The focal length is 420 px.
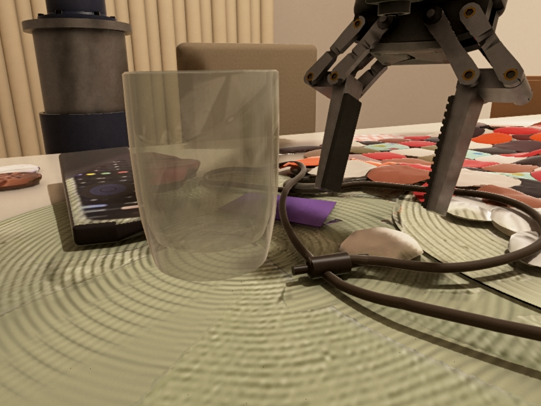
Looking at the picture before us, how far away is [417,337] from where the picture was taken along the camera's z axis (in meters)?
0.18

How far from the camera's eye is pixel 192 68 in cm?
115.2

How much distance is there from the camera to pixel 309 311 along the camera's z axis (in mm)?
201

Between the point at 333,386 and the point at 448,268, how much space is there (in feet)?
0.34

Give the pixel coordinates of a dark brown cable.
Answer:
(321, 264)

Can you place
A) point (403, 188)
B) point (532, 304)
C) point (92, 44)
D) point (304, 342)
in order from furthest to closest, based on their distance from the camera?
point (92, 44) > point (403, 188) > point (532, 304) > point (304, 342)

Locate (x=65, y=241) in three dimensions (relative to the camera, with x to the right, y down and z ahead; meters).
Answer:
(-0.142, 0.027, 0.288)

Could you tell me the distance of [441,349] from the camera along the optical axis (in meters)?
0.17

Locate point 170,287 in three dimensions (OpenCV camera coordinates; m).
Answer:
(-0.054, 0.045, 0.225)

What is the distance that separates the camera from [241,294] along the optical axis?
0.713 feet

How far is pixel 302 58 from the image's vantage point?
4.221ft

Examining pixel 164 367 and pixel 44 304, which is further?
pixel 44 304

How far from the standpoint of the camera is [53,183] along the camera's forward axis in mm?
454

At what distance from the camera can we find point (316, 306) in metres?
0.20

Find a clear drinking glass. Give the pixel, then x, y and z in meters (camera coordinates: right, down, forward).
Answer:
(230,122), at (-0.019, -0.038, 0.198)

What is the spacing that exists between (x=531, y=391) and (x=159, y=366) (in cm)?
13.6

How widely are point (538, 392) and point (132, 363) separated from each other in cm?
15.0

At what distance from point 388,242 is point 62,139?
2.175 feet

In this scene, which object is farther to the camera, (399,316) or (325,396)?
(399,316)
